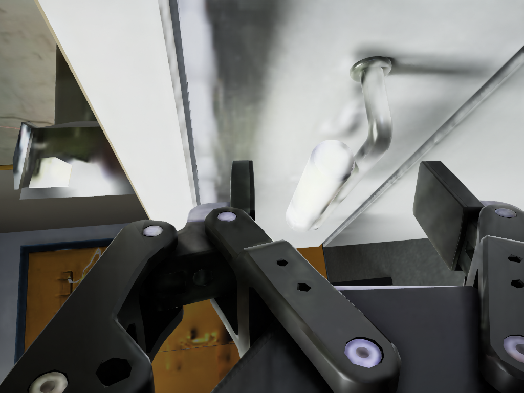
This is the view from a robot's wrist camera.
<question>lateral delta fingertips to pixel (468,179)</question>
<answer>right by 12.7 centimetres</answer>
<question>Align with pixel (212,138): left or right?</question>
<answer>left</answer>
<question>Operator check: pixel (218,147) left or right of TCP?</question>
<answer>left</answer>
<question>Ignoring left-right and up-down, how far ahead of the fingers along the gripper's pointing direction is pixel (218,147)?</question>
<answer>7.2 centimetres</answer>
<question>Along the approach axis only, how far from the fingertips to pixel (212,138)?</question>
<answer>6.4 centimetres</answer>
